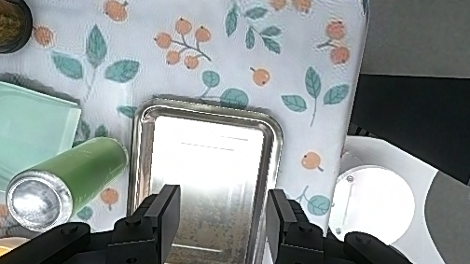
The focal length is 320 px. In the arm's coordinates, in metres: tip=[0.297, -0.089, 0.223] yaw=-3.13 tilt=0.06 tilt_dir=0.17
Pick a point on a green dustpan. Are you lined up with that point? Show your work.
Green dustpan: pixel (0, 145)
Going straight down, the gripper lands at: (242, 123)
Offset right in the picture: about -0.308 m
Offset up in the picture: about -0.049 m
Picture right, in the arm's axes = (cos(yaw), sin(yaw)) = (cos(-3.13), sin(-3.13)) = (-1.000, -0.012)
Picture up, in the arm's axes = (-sin(yaw), cos(yaw)) = (0.012, -1.000)
Move = offset right * picture right + offset up * picture up = -0.308 * (-1.000, -0.012) + (-0.049) * (0.012, -1.000) = (0.307, 0.053) m
Target = tip + move = (0.297, -0.089) + (0.307, 0.053) = (0.604, -0.036) m
Distance to move = sqrt(0.307^2 + 0.053^2) = 0.312 m
Lined up (within 0.02 m)? 0.312 >= 0.02, so no
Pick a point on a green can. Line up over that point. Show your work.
Green can: pixel (28, 195)
Going straight down, the gripper lands at: (242, 123)
Offset right in the picture: about -0.180 m
Offset up in the picture: about -0.055 m
Picture right, in the arm's axes = (cos(yaw), sin(yaw)) = (cos(-3.13), sin(-3.13)) = (-1.000, -0.012)
Picture up, in the arm's axes = (-sin(yaw), cos(yaw)) = (0.012, -1.000)
Move = offset right * picture right + offset up * picture up = -0.180 * (-1.000, -0.012) + (-0.055) * (0.012, -1.000) = (0.179, 0.057) m
Target = tip + move = (0.297, -0.089) + (0.179, 0.057) = (0.476, -0.032) m
Distance to move = sqrt(0.179^2 + 0.057^2) = 0.188 m
Lined up before moving (within 0.02 m)? 0.188 >= 0.02, so no
